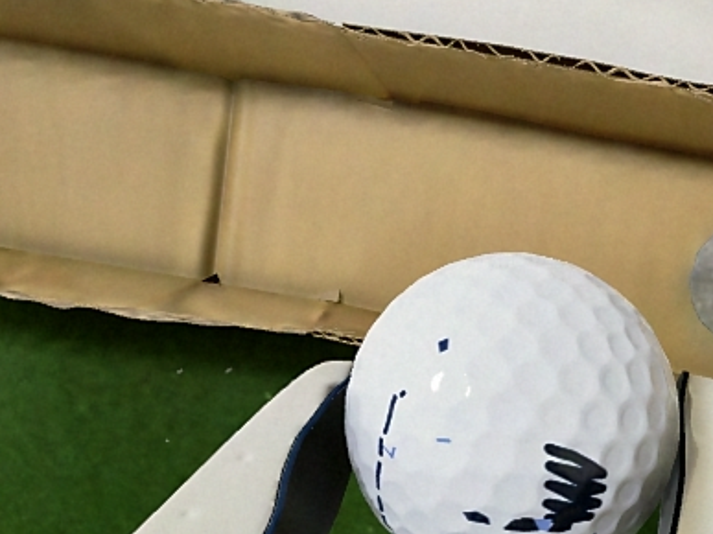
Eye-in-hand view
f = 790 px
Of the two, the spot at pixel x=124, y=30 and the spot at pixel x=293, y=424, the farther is the spot at pixel x=124, y=30.
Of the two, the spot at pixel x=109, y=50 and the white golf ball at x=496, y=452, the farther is the spot at pixel x=109, y=50.
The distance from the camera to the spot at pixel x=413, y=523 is 89 millimeters.
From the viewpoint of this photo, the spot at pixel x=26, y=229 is 200 millimeters away.
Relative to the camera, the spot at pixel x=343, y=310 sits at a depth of 184 millimeters.
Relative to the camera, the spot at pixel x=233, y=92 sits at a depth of 198 millimeters.
